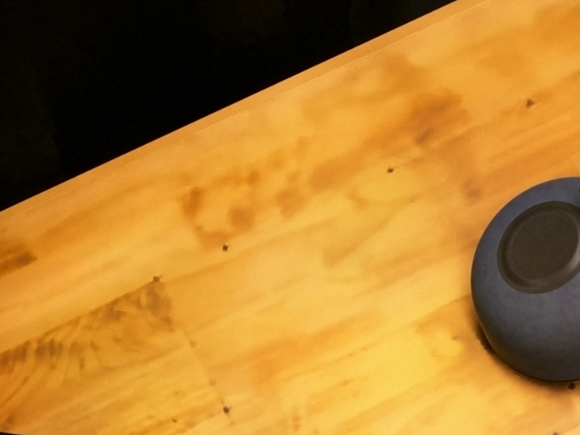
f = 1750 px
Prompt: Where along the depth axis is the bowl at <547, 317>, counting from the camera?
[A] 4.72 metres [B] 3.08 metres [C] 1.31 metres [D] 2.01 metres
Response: [C]

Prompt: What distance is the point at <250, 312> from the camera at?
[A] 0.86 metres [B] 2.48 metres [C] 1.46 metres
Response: [C]

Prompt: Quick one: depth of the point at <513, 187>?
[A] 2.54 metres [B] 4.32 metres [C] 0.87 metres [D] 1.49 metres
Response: [D]

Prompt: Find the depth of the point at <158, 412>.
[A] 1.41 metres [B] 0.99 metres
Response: [A]

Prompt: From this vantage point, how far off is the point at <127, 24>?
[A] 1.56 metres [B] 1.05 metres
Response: [A]

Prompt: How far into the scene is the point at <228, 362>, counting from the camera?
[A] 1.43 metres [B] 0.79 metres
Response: [A]

